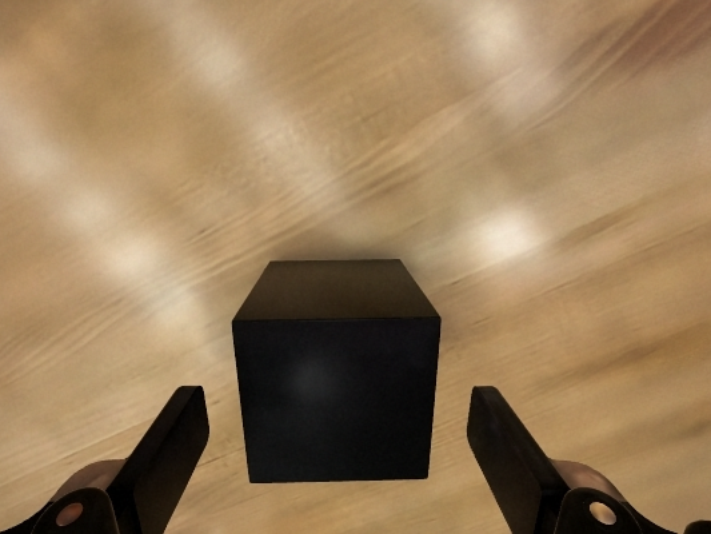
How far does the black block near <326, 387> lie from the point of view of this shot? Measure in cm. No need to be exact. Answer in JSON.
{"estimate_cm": 11}
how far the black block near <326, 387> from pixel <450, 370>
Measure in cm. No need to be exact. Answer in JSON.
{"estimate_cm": 10}
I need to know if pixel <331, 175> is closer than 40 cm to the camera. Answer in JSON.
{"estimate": true}
